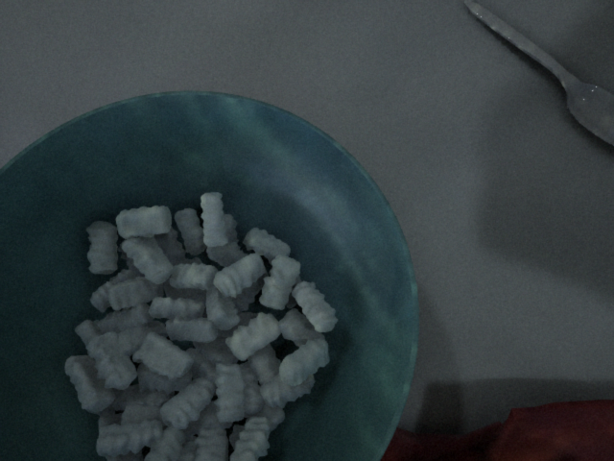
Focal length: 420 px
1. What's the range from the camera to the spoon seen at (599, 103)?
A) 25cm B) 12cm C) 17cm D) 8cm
A
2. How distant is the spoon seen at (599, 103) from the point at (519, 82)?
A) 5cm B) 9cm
A
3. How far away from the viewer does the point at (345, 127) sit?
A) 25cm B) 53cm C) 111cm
A
